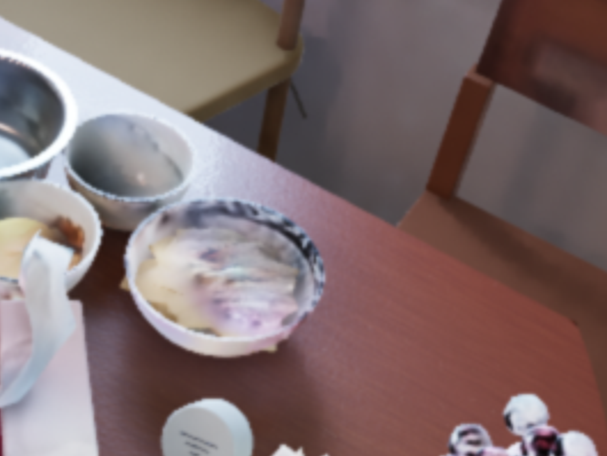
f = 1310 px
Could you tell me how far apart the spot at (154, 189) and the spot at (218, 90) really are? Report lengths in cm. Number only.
65.3
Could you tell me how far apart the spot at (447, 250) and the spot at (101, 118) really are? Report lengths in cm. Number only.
62.8
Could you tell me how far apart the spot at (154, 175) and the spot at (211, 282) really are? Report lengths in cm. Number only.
15.3
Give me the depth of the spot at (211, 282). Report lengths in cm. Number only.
100.2
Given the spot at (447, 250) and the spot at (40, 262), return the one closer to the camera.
spot at (40, 262)
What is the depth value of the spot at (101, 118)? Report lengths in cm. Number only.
109.0
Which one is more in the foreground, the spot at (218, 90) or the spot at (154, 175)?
spot at (154, 175)
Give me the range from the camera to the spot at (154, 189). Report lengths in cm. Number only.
111.2
